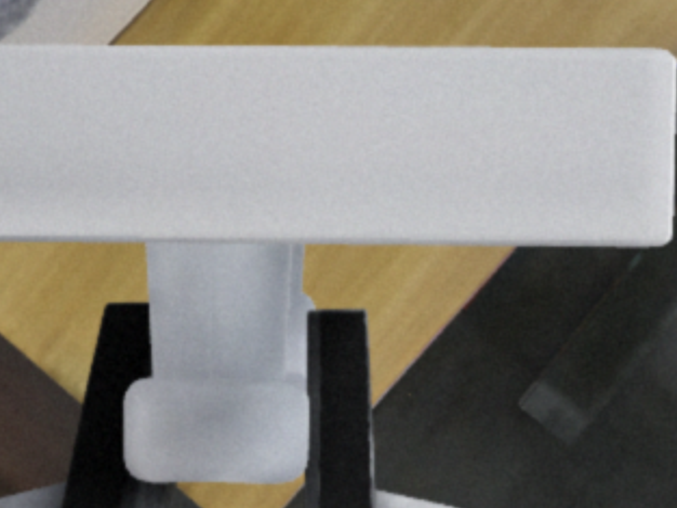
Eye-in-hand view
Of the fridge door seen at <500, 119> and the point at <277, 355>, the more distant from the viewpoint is the point at <277, 355>.
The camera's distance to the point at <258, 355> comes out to 11.1 cm.
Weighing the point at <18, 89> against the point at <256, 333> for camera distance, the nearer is the point at <18, 89>.
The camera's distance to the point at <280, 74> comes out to 5.4 cm.
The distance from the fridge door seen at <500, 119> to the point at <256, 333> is 6.0 cm.
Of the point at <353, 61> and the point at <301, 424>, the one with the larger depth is the point at <301, 424>.
